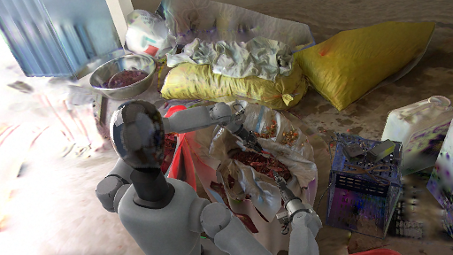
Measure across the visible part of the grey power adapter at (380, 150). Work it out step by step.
True size ≈ 14.1 cm
Opposite edges: (368, 158), (393, 143)
Apparent size = √((393 − 368)² + (158 − 143)²) = 29 px
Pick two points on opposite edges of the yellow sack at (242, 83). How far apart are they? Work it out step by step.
True size ≈ 125.4 cm
Opposite edges: (164, 80), (306, 87)
Apparent size = √((306 − 164)² + (87 − 80)²) = 142 px
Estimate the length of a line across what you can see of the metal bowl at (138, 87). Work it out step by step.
True size ≈ 61.0 cm
Opposite edges: (93, 86), (157, 68)
Apparent size = √((157 − 93)² + (86 − 68)²) = 66 px
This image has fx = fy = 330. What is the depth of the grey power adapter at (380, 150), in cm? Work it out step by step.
Depth = focal length × true size / apparent size = 330 × 14.1 / 29 = 160.4 cm
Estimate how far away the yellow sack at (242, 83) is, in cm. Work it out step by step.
Depth = focal length × true size / apparent size = 330 × 125.4 / 142 = 291.4 cm
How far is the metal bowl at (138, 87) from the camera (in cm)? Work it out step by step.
Depth = focal length × true size / apparent size = 330 × 61.0 / 66 = 305.0 cm
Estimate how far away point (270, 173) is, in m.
1.687
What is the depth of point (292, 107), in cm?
265.2
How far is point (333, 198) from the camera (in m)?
1.961
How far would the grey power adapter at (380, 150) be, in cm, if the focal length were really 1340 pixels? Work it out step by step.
Depth = focal length × true size / apparent size = 1340 × 14.1 / 29 = 651.5 cm
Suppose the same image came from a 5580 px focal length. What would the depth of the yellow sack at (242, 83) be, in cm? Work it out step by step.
Depth = focal length × true size / apparent size = 5580 × 125.4 / 142 = 4927.7 cm
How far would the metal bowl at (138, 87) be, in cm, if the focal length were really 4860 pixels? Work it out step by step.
Depth = focal length × true size / apparent size = 4860 × 61.0 / 66 = 4491.8 cm
